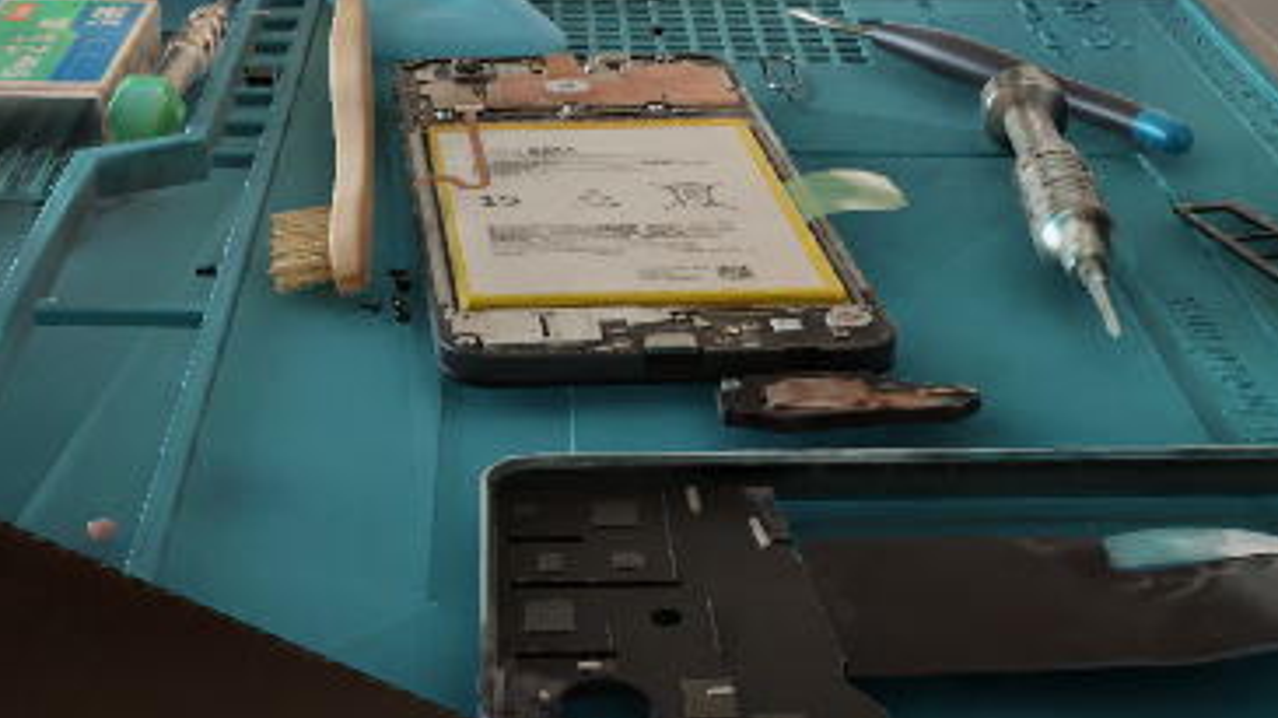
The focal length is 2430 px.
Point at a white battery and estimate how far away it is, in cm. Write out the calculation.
Pixel: (646, 197)
Edges: (444, 217), (839, 211)
Span in the image = √((839 - 444)² + (217 - 211)²) = 395 px
Real span ≈ 7.1 cm
Distance = focal length · real span / span in the image = 2430 · 7.1 / 395 = 43.7 cm
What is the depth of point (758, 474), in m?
0.35
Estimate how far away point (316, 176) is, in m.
0.49
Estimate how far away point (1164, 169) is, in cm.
48.7
